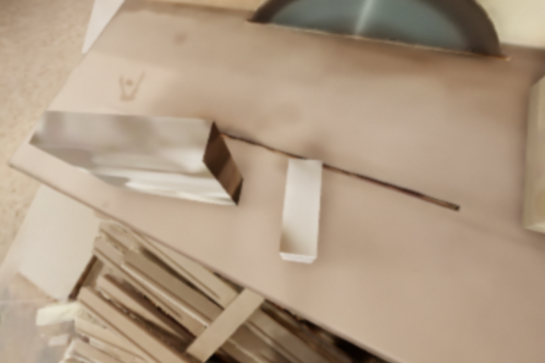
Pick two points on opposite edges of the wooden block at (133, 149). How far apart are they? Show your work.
Physical span ~ 12.1 cm
Edges: (31, 135), (236, 164)
Span in the image = sqrt((236 - 31)**2 + (164 - 135)**2) = 207 px
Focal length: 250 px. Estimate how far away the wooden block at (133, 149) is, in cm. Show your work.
Depth = focal length * physical span / span in the image = 250 * 12.1 / 207 = 14.6 cm
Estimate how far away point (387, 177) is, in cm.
17.7
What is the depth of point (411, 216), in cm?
16.5
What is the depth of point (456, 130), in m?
0.178
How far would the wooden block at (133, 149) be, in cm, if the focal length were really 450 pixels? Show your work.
Depth = focal length * physical span / span in the image = 450 * 12.1 / 207 = 26.3 cm
